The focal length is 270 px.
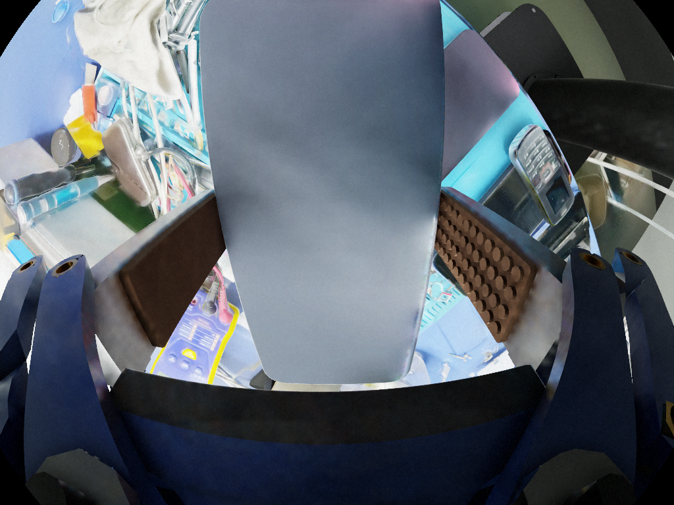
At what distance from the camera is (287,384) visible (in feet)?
0.845

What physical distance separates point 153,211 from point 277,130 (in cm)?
20.8

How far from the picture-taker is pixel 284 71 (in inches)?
2.45

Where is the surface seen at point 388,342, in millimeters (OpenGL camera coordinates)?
(22, -38, -109)

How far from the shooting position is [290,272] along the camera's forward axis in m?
0.093

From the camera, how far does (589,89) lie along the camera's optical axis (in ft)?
0.905

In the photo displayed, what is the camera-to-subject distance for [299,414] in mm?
19

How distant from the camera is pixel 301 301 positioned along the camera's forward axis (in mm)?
99

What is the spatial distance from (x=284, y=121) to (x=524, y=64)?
29.02 inches

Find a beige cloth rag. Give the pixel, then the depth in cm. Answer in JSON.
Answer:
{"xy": [131, 58], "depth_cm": 11.8}

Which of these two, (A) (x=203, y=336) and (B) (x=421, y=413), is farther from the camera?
(A) (x=203, y=336)

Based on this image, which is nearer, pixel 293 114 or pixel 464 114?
pixel 293 114

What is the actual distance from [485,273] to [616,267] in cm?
3.2

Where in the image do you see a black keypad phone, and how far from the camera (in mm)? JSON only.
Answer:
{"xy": [534, 164], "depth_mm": 177}

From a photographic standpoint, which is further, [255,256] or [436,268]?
[436,268]

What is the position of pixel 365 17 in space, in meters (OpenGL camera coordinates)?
(0.008, 0.065, -0.054)

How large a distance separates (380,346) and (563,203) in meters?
0.236

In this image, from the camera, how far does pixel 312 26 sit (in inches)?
2.19

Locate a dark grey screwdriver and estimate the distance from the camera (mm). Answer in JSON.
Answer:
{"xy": [54, 179], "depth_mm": 114}

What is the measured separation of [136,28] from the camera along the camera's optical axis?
0.108m
